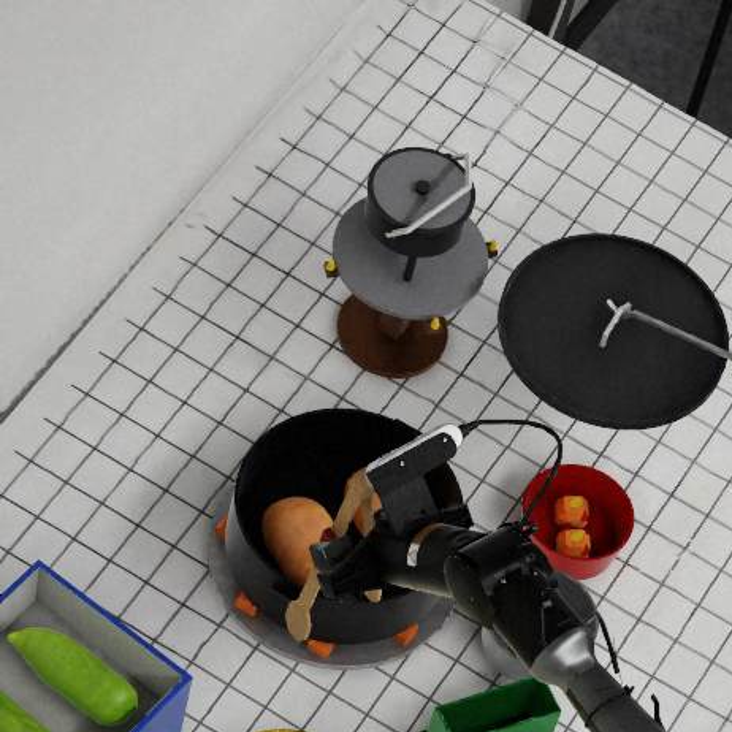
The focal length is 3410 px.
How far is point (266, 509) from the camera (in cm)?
313.2
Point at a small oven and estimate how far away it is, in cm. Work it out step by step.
Position in the image: (417, 217)
Edge pixels: (419, 147), (419, 258)
Size in the image = 258 - 147 = 111 px
Actual size ≈ 10.7 cm
Depth = focal length × actual size / size in the image = 3410 × 10.7 / 111 = 328.7 cm
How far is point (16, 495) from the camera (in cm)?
316.3
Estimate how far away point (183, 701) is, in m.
2.976
